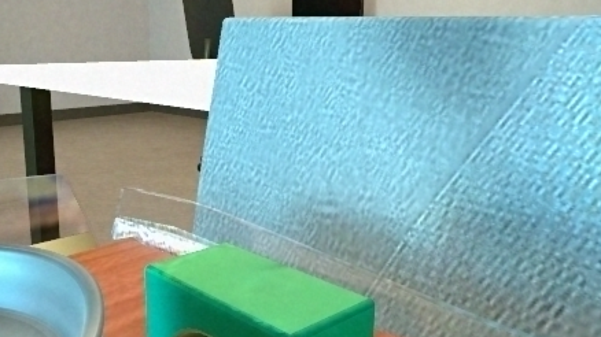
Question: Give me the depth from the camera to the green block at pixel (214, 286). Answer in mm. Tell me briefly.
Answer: About 158mm.

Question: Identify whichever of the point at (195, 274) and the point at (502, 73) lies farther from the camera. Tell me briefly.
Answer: The point at (502, 73) is deeper.

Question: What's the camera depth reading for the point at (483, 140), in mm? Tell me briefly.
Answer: 350mm.

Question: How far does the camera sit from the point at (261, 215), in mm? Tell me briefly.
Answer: Around 457mm.

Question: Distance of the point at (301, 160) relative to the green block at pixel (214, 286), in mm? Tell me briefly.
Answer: Around 280mm.

